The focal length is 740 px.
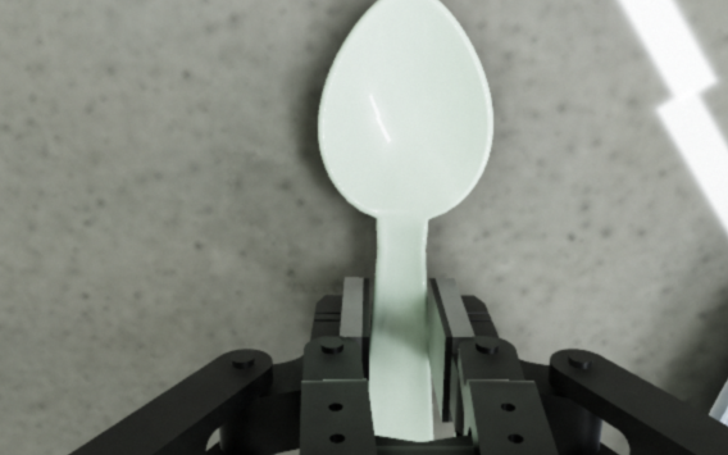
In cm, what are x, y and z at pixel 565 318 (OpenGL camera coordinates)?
(6.1, -2.8, -22.4)

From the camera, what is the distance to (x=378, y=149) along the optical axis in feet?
0.604

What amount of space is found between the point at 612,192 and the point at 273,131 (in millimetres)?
98

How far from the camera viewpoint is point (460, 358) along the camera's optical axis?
0.152 m

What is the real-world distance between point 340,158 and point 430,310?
4.7 centimetres

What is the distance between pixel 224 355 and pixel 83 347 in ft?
0.303

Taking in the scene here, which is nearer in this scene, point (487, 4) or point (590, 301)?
point (487, 4)

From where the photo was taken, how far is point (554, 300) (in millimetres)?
222

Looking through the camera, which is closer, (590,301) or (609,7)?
(609,7)

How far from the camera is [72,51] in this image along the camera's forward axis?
0.196m

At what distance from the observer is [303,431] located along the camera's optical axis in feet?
0.392

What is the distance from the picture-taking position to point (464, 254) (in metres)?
0.217

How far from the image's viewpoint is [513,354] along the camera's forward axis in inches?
6.07

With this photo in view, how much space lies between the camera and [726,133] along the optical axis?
20.7 cm

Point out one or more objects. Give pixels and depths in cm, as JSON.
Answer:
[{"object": "light green spoon", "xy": [388, 142], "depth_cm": 18.4}]

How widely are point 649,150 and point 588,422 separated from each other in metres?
0.091

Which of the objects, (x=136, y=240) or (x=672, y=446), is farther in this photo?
(x=136, y=240)

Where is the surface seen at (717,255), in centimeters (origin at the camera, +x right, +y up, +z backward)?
(10.4, -0.8, -21.9)
